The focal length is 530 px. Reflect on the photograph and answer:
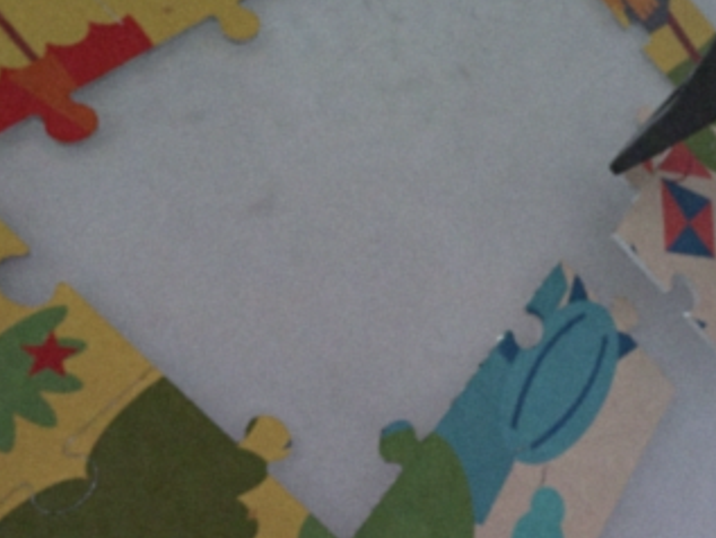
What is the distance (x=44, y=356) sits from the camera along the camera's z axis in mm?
108

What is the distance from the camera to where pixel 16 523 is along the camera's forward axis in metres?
0.096

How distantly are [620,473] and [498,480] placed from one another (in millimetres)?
42

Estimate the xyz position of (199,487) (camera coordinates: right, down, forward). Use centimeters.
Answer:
(-3.2, 4.7, 10.7)

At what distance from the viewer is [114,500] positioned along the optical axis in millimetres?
102

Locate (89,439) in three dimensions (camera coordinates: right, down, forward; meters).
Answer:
(-0.053, 0.036, 0.105)

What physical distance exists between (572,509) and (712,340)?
0.064m

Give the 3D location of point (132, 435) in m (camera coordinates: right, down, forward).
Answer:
(-0.045, 0.036, 0.108)

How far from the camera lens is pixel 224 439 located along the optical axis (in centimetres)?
11.3

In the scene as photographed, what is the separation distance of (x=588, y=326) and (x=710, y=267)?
1.58 inches

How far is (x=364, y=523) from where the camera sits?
0.376 ft

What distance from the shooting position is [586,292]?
16.1 cm

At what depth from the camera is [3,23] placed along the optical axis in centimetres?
13.2

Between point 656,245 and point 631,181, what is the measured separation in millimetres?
20

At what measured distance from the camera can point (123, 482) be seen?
104 mm

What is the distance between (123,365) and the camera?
0.112 m
